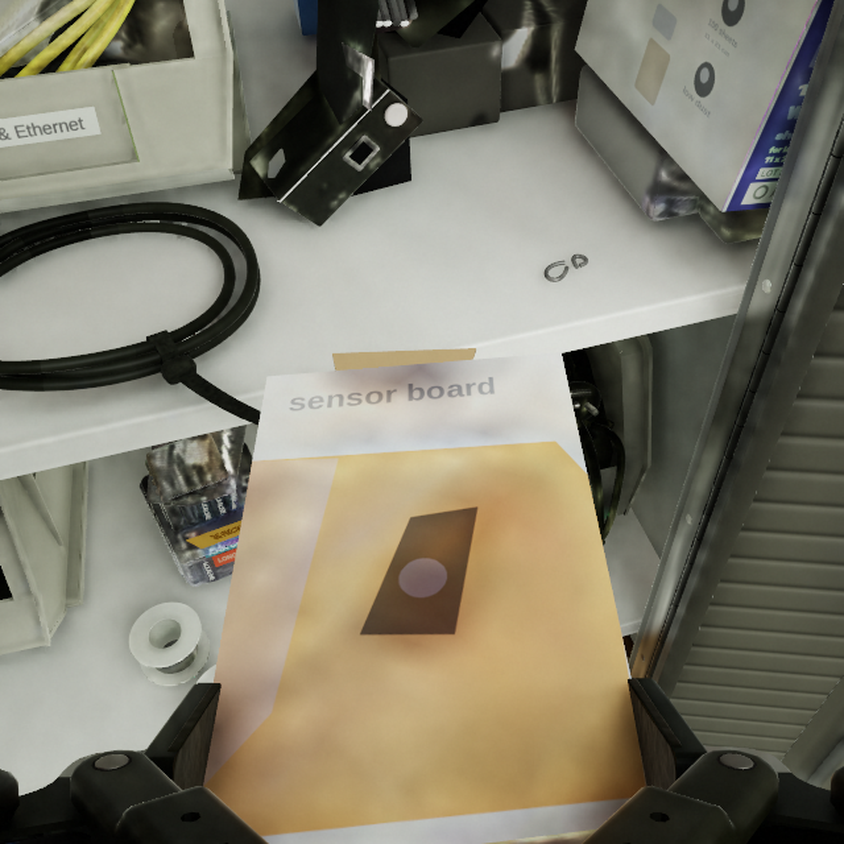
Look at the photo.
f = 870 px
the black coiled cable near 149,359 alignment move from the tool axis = Left by 4 inches; up by 3 inches
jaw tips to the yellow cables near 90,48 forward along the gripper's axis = 9 inches
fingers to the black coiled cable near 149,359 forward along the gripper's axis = 7 inches
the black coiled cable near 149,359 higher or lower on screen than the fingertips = Higher
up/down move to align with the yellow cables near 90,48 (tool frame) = Up by 9 inches
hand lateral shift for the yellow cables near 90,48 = Left by 6 inches
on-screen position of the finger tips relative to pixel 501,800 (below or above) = Above
